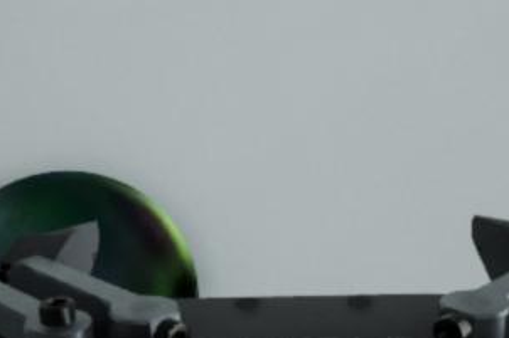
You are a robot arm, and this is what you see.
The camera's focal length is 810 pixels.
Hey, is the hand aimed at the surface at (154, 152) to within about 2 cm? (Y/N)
N
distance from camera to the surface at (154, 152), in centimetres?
approximately 32.7 cm
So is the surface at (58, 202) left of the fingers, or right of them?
left
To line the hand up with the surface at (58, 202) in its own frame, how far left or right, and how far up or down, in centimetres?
left 8.1 cm, then down 1.3 cm
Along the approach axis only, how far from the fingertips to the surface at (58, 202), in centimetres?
approximately 6.6 cm
